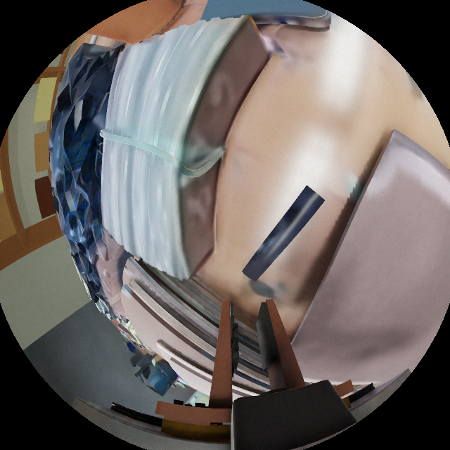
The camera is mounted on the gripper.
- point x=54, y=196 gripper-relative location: Left: 7.7 inches / up: 3.0 inches / forward: 1.8 inches.
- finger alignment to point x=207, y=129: Left: 0.8 inches / up: 4.0 inches.
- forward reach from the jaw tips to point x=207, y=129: 0.3 inches.
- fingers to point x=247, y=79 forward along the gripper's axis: 0.5 inches.
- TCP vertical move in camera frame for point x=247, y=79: Up.
